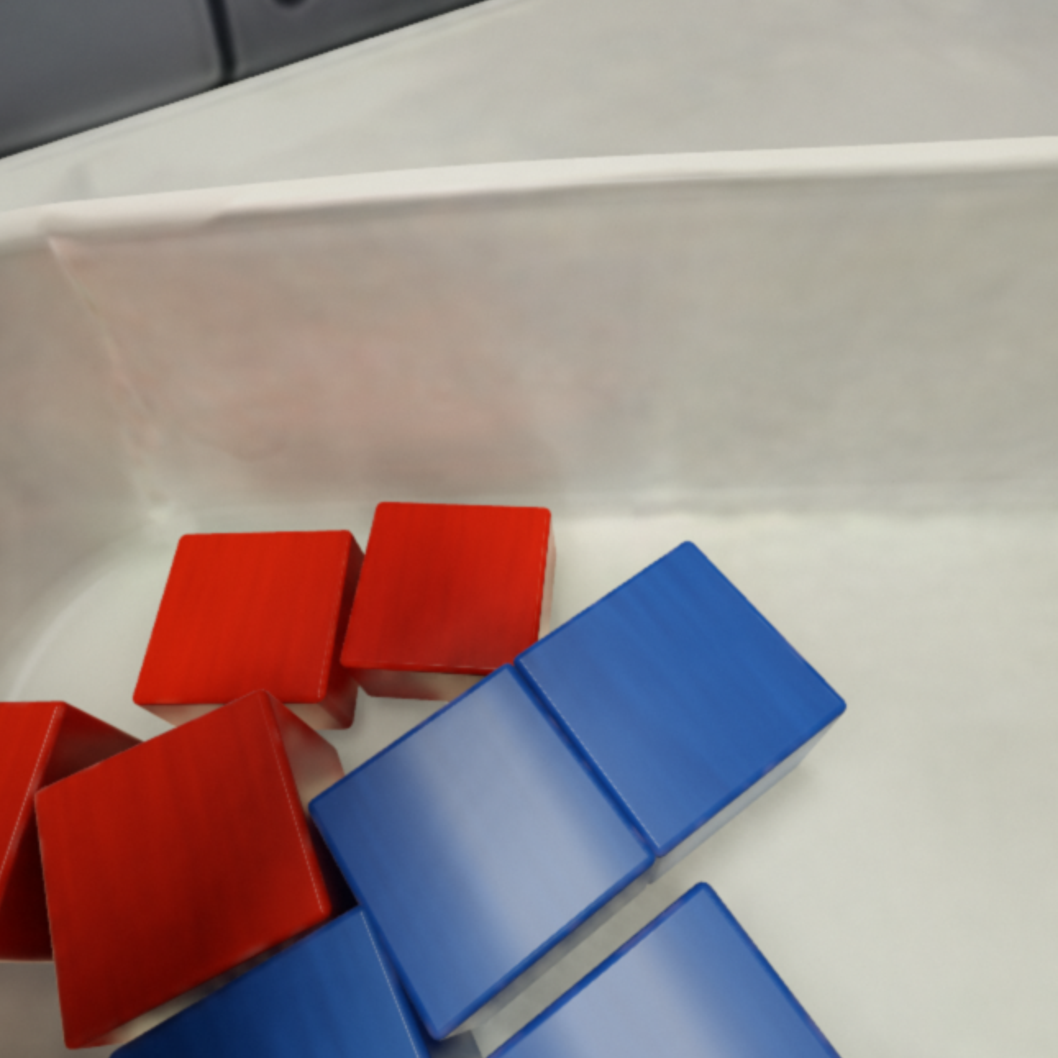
Compute the depth of the red block at pixel column 453, row 565 in camera coordinates. Give it in centimeters. Reply in plain English.
The photo places the red block at pixel column 453, row 565 at a depth of 12.7 centimeters.
Would you mind estimating how wide the blue block at pixel column 642, row 693 is, in centimeters? Reply in plain English.
Width-wise, the blue block at pixel column 642, row 693 comes in at 3.1 centimeters.
Between the red block at pixel column 453, row 565 and the blue block at pixel column 642, row 693, what's the distance, in centimeters? Reply in plain English.
The distance of the red block at pixel column 453, row 565 from the blue block at pixel column 642, row 693 is about 4.4 centimeters.
